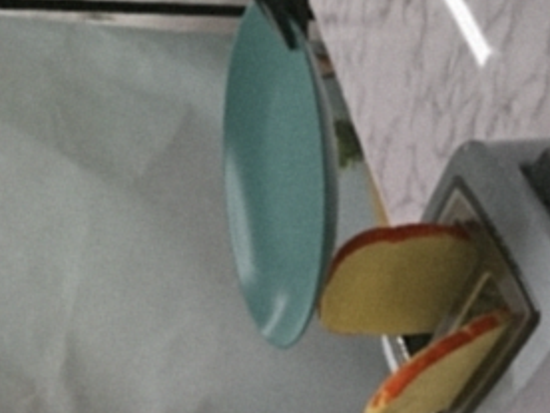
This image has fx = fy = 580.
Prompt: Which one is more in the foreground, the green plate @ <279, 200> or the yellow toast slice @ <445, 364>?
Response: yellow toast slice

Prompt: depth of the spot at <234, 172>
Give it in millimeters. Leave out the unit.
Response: 409

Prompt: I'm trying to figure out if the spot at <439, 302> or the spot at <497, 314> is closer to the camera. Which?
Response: spot at <497, 314>

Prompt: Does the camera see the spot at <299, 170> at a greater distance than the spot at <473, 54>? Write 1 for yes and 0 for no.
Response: 0

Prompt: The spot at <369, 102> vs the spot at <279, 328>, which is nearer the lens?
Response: spot at <279, 328>

